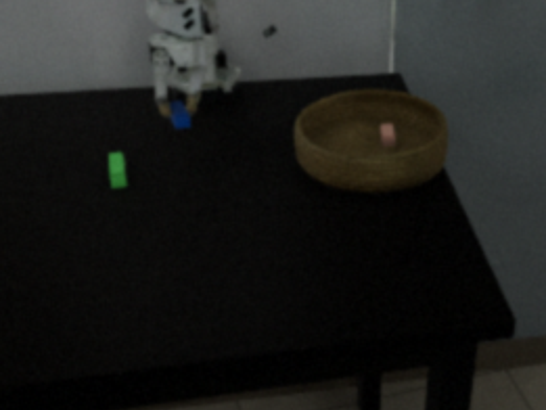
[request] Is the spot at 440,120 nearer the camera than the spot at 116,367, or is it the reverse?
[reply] The spot at 116,367
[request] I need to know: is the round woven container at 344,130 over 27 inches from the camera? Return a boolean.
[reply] True
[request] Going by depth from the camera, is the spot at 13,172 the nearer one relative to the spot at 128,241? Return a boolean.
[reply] False
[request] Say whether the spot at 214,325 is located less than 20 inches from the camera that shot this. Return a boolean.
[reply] False
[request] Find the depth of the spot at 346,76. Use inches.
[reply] 53.3 inches
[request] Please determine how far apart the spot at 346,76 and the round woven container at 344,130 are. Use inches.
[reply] 8.0 inches
